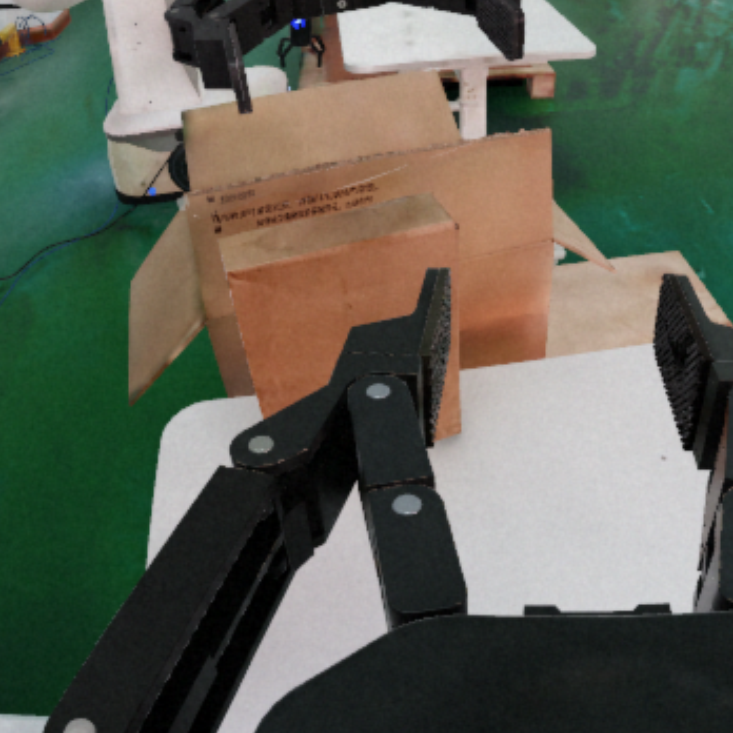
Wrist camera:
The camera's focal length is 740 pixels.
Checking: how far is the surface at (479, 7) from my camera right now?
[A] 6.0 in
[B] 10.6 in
B
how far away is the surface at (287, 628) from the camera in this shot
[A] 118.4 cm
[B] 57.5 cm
B
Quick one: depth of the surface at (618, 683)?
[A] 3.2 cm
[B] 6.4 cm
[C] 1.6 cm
B
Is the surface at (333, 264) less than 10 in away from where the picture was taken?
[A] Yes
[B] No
B
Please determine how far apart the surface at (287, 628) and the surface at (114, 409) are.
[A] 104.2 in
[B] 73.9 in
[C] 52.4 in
C
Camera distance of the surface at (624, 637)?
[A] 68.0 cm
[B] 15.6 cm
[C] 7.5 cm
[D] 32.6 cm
C
